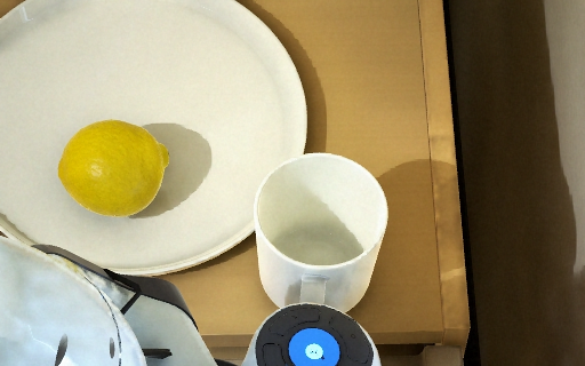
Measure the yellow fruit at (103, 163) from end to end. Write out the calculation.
True size ≈ 7.3 cm
Edges: (64, 150), (161, 184)
Size in the image = sqrt((161 - 64)^2 + (184 - 150)^2) = 103 px
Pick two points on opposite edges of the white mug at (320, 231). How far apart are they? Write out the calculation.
True size ≈ 8.7 cm
Edges: (254, 226), (382, 237)
Size in the image = sqrt((382 - 254)^2 + (237 - 226)^2) = 128 px
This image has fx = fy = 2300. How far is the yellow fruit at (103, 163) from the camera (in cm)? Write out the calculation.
Depth = focal length * true size / size in the image = 2300 * 7.3 / 103 = 163.0 cm
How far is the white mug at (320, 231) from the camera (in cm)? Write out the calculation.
Depth = focal length * true size / size in the image = 2300 * 8.7 / 128 = 156.3 cm
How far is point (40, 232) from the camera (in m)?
1.67
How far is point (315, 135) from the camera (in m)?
1.72
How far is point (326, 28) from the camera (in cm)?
177.3
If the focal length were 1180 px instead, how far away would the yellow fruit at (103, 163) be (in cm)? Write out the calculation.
Depth = focal length * true size / size in the image = 1180 * 7.3 / 103 = 83.6 cm
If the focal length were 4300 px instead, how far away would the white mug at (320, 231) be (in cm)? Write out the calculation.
Depth = focal length * true size / size in the image = 4300 * 8.7 / 128 = 292.3 cm
